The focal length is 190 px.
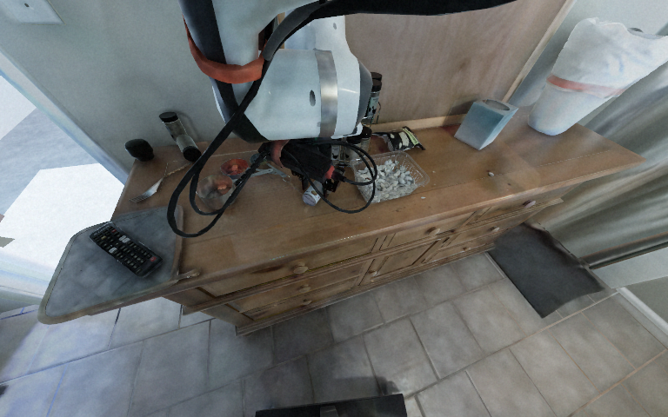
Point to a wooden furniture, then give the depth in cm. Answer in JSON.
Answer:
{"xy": [449, 252], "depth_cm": 115.7}

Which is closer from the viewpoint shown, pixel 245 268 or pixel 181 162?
pixel 245 268

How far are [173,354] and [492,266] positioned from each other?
201.9 cm

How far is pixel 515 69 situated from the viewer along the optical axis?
28.38 inches

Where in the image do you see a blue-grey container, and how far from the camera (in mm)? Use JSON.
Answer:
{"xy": [489, 109], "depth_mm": 645}

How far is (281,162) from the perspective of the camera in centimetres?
33.6

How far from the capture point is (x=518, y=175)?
25.48 inches

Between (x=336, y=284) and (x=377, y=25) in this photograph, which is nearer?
(x=377, y=25)

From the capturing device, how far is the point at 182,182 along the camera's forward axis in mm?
169

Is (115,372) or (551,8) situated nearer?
(551,8)

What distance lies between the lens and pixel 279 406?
89.5 cm

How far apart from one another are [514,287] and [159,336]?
2157 mm

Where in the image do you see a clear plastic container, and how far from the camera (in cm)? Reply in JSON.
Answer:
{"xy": [406, 158], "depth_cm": 56.6}

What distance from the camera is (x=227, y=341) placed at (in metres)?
1.025

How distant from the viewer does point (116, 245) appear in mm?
375

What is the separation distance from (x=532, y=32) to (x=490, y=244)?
3.913 feet

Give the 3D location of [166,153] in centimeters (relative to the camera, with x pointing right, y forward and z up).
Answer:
(-52.1, 60.2, 17.2)

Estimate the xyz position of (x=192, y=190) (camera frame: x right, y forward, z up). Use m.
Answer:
(-0.146, 0.200, 0.018)

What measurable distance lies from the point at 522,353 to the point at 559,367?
189 millimetres

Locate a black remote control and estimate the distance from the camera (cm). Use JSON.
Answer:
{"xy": [119, 241], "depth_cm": 38.2}

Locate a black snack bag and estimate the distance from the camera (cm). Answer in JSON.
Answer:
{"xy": [400, 139], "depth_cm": 64.3}

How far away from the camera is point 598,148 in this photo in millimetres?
790
